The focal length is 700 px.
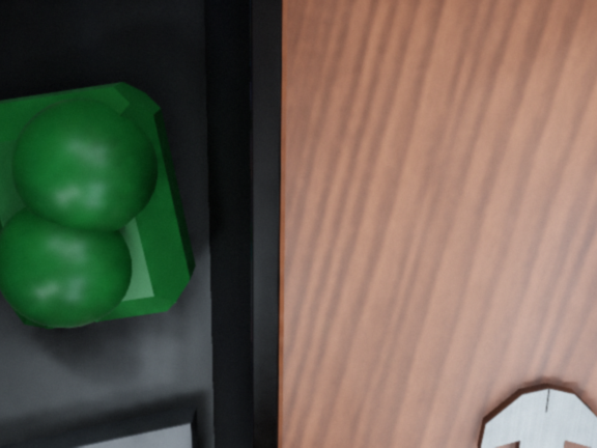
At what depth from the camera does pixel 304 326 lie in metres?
0.20

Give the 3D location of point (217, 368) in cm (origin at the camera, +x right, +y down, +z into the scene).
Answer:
(-1.2, 2.2, 10.7)

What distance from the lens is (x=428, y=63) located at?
0.18m

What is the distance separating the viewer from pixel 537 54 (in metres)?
0.18

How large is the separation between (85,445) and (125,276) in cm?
3.4

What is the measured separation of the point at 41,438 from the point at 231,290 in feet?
0.13

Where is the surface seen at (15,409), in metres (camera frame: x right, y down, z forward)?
(-0.043, 0.028, 0.110)

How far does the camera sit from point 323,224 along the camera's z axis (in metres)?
0.19

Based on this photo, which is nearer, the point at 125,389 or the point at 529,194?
the point at 125,389

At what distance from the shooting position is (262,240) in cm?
7.2

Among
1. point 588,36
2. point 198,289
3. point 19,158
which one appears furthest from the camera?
point 588,36

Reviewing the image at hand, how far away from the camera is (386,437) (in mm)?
213

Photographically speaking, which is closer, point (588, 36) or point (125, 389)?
point (125, 389)

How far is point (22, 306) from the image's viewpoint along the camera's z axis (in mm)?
84

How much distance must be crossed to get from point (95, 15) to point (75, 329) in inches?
1.78

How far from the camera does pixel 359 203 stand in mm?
191

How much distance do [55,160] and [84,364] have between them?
0.133 feet

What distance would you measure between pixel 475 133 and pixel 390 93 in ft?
0.08

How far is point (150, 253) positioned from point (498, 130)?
0.12 metres

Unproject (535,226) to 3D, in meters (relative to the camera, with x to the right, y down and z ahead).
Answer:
(0.066, 0.001, 0.192)

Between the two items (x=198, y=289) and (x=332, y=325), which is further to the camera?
(x=332, y=325)

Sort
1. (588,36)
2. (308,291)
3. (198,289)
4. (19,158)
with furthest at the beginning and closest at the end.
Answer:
(308,291), (588,36), (198,289), (19,158)

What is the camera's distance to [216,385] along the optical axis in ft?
0.35
